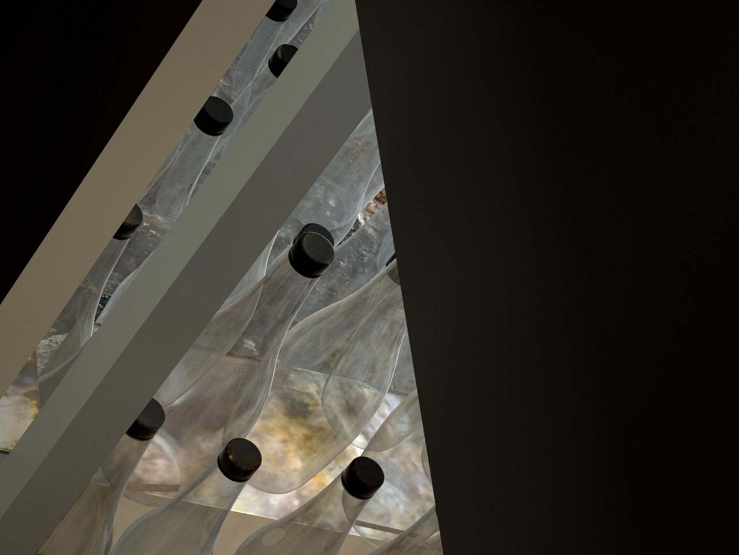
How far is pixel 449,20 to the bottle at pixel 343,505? 1204 mm
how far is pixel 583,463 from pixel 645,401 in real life 36 mm
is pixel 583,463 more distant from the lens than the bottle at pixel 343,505 No
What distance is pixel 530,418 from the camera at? 987 mm
